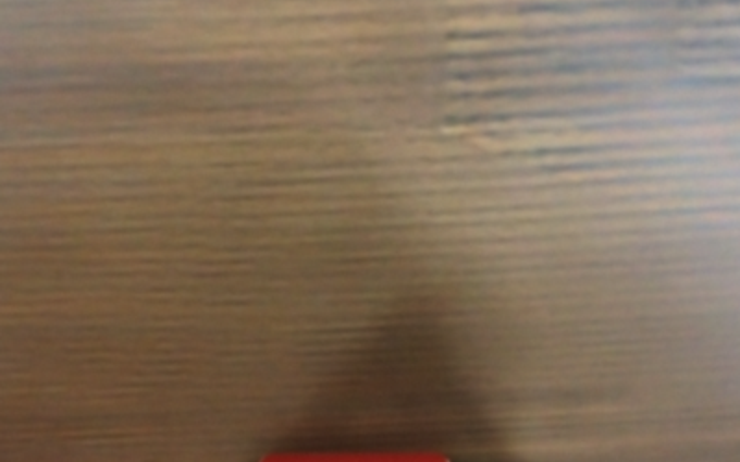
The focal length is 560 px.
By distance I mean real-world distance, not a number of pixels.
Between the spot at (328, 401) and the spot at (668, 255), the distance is two inches.
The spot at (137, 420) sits three inches from the camera.
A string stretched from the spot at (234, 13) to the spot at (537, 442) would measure three inches.
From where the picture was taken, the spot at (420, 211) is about three inches away.
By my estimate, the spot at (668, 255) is three inches from the camera.
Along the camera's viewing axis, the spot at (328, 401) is three inches out.
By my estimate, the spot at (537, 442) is three inches from the camera.
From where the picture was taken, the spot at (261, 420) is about three inches away.
